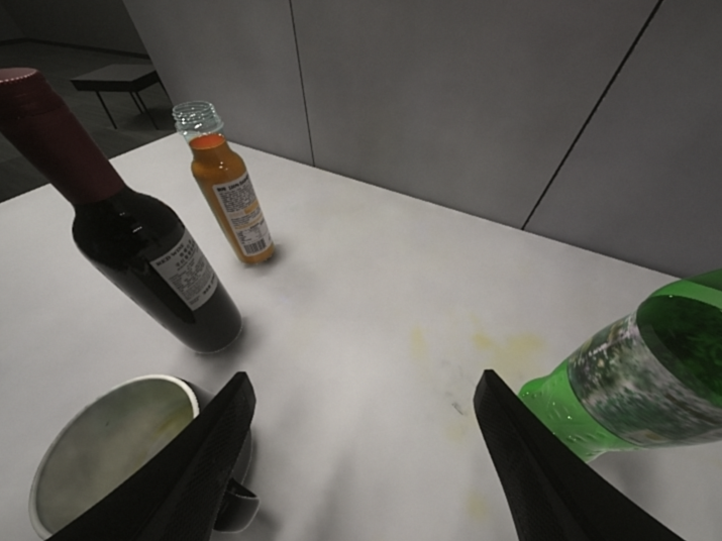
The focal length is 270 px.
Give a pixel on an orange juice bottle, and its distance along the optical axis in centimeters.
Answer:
(219, 159), 26.9 centimeters

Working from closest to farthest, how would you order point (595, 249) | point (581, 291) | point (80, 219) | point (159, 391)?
point (80, 219), point (159, 391), point (581, 291), point (595, 249)

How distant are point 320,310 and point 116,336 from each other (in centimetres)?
22.5

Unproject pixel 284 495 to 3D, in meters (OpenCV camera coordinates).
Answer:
(-0.059, 0.176, 0.208)

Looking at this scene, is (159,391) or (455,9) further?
(455,9)

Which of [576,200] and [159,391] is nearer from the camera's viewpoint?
[159,391]

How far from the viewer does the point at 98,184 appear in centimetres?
15.7

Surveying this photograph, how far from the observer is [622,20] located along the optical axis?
0.766 feet

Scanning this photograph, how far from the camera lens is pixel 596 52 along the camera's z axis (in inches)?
10.00

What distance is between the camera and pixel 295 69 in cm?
42.9

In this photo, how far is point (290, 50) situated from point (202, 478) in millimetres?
525

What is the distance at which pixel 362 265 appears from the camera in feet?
1.197

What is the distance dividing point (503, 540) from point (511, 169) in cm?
39.3

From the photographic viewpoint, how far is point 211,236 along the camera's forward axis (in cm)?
40.9

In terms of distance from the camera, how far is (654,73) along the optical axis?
24.4cm

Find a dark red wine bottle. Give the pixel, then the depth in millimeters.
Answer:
(192, 294), 221 millimeters

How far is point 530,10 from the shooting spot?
10.17 inches

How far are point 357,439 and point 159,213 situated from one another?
0.236 metres

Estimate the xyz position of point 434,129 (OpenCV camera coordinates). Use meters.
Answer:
(0.108, -0.203, 0.380)
